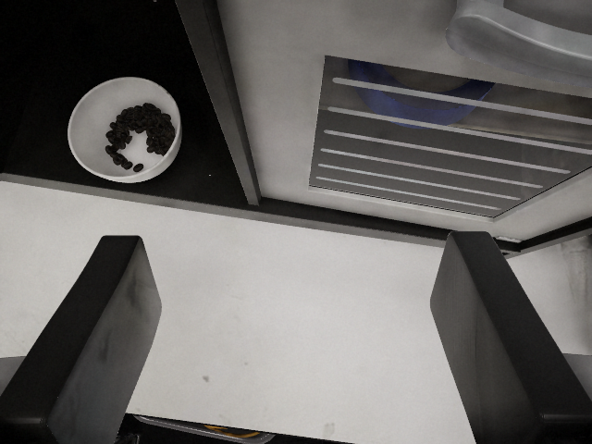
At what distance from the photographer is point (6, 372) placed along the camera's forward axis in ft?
0.179

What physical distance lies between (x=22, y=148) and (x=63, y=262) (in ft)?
0.477

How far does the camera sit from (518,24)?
130 millimetres

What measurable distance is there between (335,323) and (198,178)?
0.240 m

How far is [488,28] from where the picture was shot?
0.431 feet

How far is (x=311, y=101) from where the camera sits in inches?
9.50

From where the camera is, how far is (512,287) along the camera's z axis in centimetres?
6.3

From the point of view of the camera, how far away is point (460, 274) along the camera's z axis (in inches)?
2.81

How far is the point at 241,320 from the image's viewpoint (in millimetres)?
496

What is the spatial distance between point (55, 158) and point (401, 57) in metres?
0.424

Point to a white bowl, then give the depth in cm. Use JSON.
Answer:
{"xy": [92, 155], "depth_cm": 43.8}

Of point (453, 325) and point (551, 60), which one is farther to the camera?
point (551, 60)

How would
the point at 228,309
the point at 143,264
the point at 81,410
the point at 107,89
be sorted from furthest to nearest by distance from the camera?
the point at 228,309
the point at 107,89
the point at 143,264
the point at 81,410

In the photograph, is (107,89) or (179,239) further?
(179,239)

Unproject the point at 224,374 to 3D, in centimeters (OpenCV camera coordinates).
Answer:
(-8.6, 18.2, 48.0)

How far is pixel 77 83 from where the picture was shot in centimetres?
48.5

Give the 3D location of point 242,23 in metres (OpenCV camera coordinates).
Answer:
(-0.025, -0.093, 0.187)

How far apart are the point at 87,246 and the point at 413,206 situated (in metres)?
0.405
